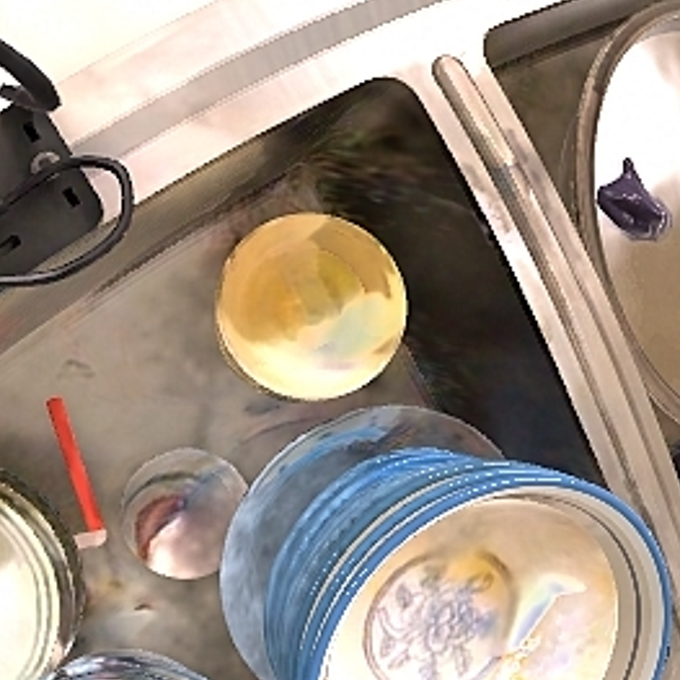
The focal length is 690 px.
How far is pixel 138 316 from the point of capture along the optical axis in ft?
1.617

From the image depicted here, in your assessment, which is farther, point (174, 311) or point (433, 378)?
point (433, 378)

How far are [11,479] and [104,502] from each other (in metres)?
0.083

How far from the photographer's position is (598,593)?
1.153 feet

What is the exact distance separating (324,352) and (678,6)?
411mm

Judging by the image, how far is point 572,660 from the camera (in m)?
0.360

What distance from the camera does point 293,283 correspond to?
17.89 inches

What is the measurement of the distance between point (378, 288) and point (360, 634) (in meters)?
0.212

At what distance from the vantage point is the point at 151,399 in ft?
1.627

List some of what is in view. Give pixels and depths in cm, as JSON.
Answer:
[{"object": "small yellowish bowl", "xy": [319, 301], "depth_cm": 45.7}]

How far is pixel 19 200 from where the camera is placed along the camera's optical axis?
0.881 ft

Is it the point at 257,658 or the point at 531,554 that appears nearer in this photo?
the point at 531,554

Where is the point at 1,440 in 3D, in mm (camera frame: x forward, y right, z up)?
(465, -250, -67)

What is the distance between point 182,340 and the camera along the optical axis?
0.502m

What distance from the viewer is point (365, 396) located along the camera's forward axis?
541 mm

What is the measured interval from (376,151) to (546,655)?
0.320 meters

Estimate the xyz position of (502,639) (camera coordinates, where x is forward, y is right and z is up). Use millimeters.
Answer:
(380, 100, -177)

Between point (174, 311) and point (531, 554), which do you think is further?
point (174, 311)
